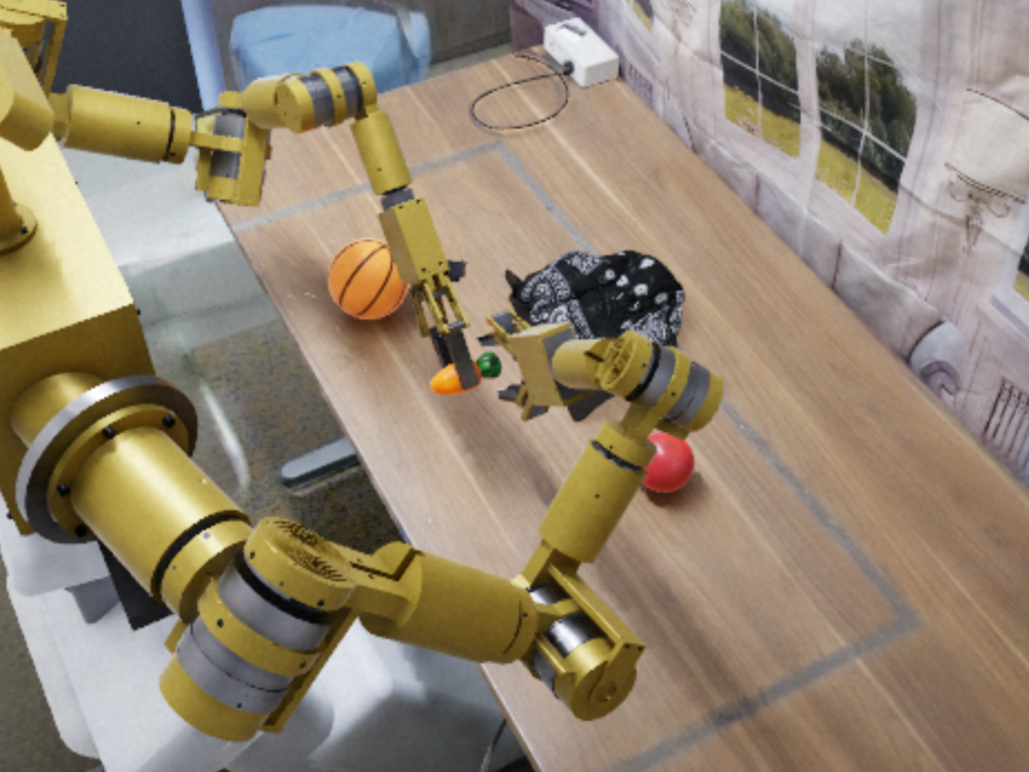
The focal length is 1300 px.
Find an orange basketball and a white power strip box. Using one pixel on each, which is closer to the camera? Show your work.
Orange basketball: pixel (375, 293), depth ≈ 182.4 cm
White power strip box: pixel (584, 41), depth ≈ 228.1 cm
Compare the depths: 182.4 < 228.1
Closer: orange basketball
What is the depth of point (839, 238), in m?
1.871
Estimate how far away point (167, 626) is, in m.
1.538
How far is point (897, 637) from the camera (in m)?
1.539
